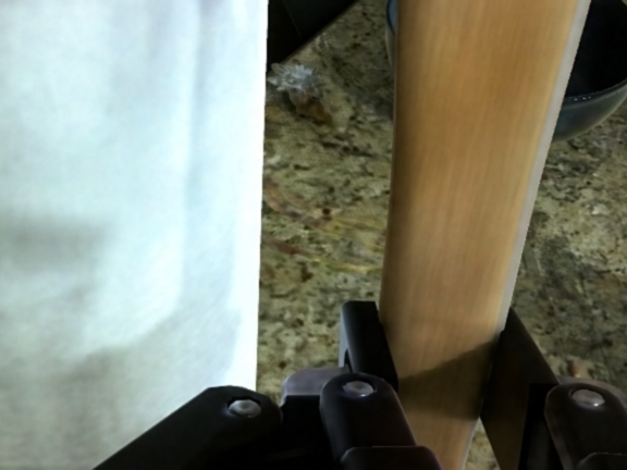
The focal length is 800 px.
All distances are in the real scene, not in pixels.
est. distance the spot at (74, 9) to the spot at (556, 77): 3.5 inches.
est. distance the spot at (115, 5) to the spot at (157, 222): 2.5 inches.
est. distance the spot at (623, 367) to the spot at (528, 379): 13.4 inches.
closer to viewer the spot at (528, 379) vs the spot at (623, 367): The spot at (528, 379).
measured depth of the spot at (115, 5): 6.2 inches.
greater camera distance (the spot at (297, 193), the spot at (74, 9)): The spot at (297, 193).
sensor-to-spot at (556, 77) distance: 5.1 inches.
